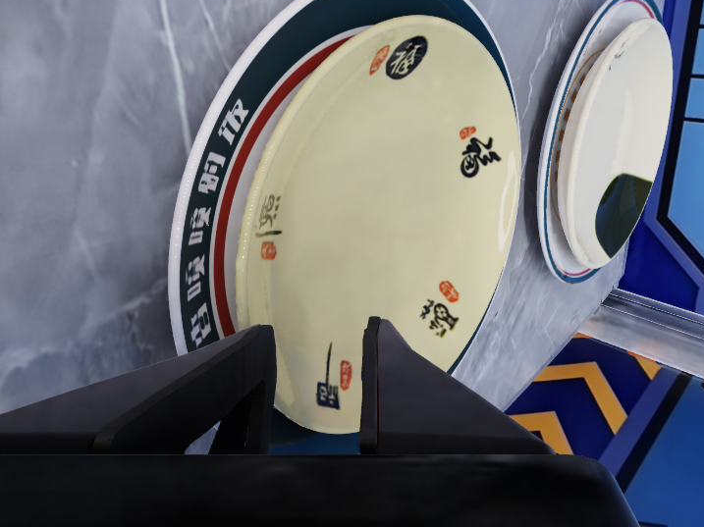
Move the end effector until it points at the spot at (81, 257) — how far in each direction, sideways and vertical? Use inches. Use signs: + is right and down.
Answer:
[-2.4, -0.7]
The cream plate seen at (605, 153) is on the left or the right of the end effector?
Answer:
right
Is the fingertip distance to the spot at (64, 80) shorter than 6 inches? Return a boolean.
Answer:
True
